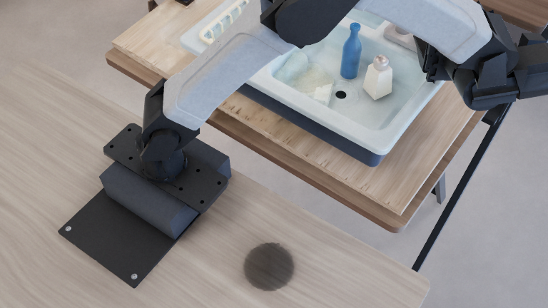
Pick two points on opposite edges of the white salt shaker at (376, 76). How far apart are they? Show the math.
Actual size ≈ 4.4 cm
Opposite edges: (365, 76), (392, 77)
Apparent size = sqrt((392 - 365)^2 + (77 - 76)^2) = 27 px
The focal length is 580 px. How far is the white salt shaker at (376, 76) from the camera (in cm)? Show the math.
Depth = focal length * actual size / apparent size = 580 * 4.4 / 27 = 94.5 cm
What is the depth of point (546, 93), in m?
0.762
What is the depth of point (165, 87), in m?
0.761
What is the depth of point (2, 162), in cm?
95.6
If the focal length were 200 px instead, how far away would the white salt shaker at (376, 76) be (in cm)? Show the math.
Depth = focal length * actual size / apparent size = 200 * 4.4 / 27 = 32.6 cm
